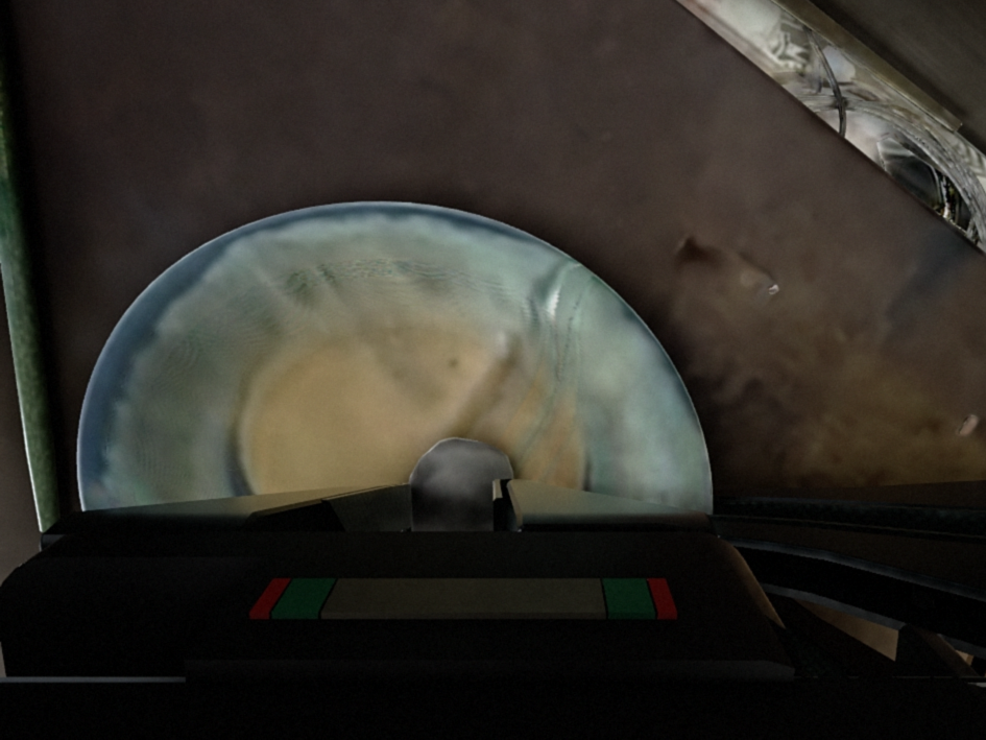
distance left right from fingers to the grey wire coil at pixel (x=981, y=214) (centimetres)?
Right by 18.1 centimetres.
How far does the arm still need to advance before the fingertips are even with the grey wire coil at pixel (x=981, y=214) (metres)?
0.120 metres.
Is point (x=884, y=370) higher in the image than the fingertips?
Yes.
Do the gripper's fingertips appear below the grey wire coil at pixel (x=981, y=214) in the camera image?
Yes.
